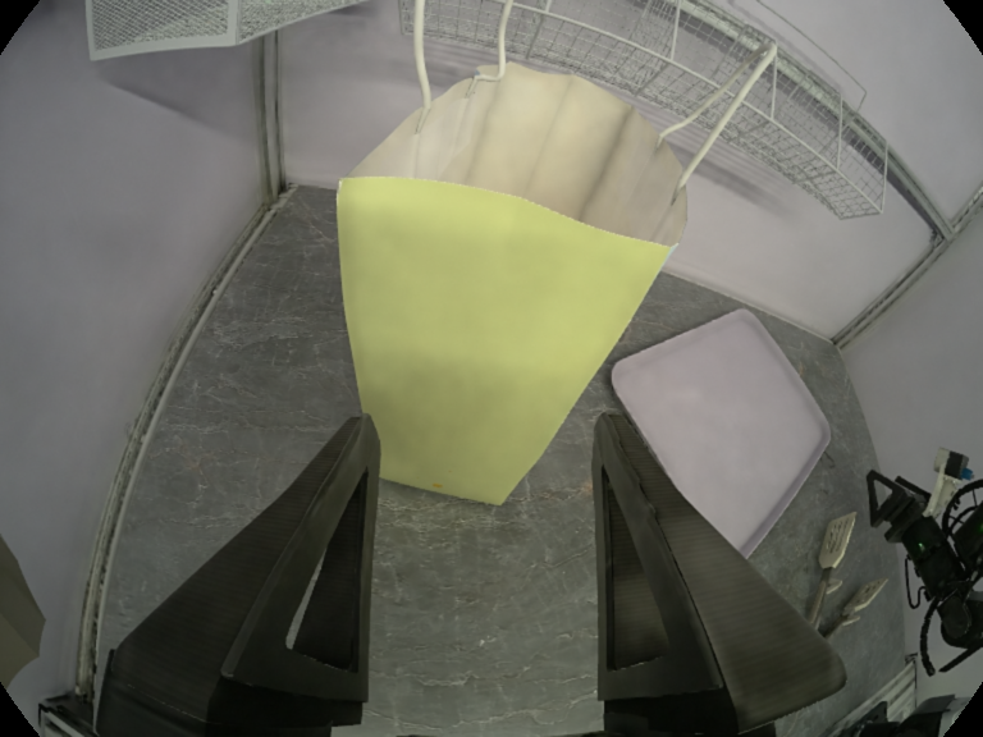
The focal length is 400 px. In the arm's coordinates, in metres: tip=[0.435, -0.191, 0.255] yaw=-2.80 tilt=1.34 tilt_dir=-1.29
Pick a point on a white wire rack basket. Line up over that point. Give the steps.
White wire rack basket: at (539, 12)
Going straight down, the gripper lands at: (415, 550)
Offset right in the image ≈ 0.023 m
Offset up in the image ≈ 0.305 m
Image right, in the arm's axes = (cos(yaw), sin(yaw)) = (cos(-2.80), sin(-2.80)) = (-0.942, -0.335)
Image up, in the arm's axes = (-sin(yaw), cos(yaw)) = (0.335, -0.942)
Move = offset right * image right + offset up * image up = 0.023 * (-0.942, -0.335) + 0.305 * (0.335, -0.942) = (0.081, -0.295) m
Target = tip + move = (0.435, -0.191) + (0.081, -0.295) = (0.516, -0.486) m
Length of the move = sqrt(0.081^2 + (-0.295)^2) = 0.306 m
Lined up before the move (within 0.02 m)? 0.306 >= 0.02, so no
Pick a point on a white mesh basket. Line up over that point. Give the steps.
White mesh basket: at (237, 13)
Going straight down, the gripper lands at: (415, 550)
Offset right in the image ≈ -0.153 m
Offset up in the image ≈ 0.189 m
Image right, in the arm's axes = (cos(yaw), sin(yaw)) = (cos(-2.80), sin(-2.80)) = (-0.942, -0.335)
Image up, in the arm's axes = (-sin(yaw), cos(yaw)) = (0.335, -0.942)
Move = offset right * image right + offset up * image up = -0.153 * (-0.942, -0.335) + 0.189 * (0.335, -0.942) = (0.207, -0.127) m
Target = tip + move = (0.435, -0.191) + (0.207, -0.127) = (0.642, -0.318) m
Length of the move = sqrt(0.207^2 + (-0.127)^2) = 0.243 m
Lined up before the move (within 0.02 m)? 0.243 >= 0.02, so no
